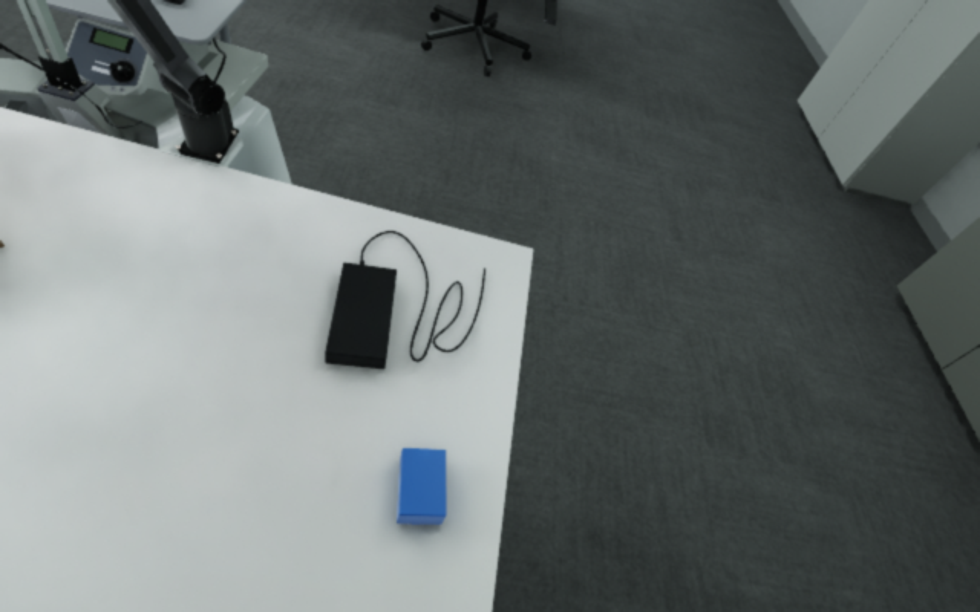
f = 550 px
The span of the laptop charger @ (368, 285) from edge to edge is 8.9 centimetres.
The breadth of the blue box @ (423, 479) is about 6.3 centimetres.
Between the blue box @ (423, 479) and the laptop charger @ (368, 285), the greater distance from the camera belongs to the laptop charger.
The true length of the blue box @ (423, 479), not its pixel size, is 9.5 centimetres.
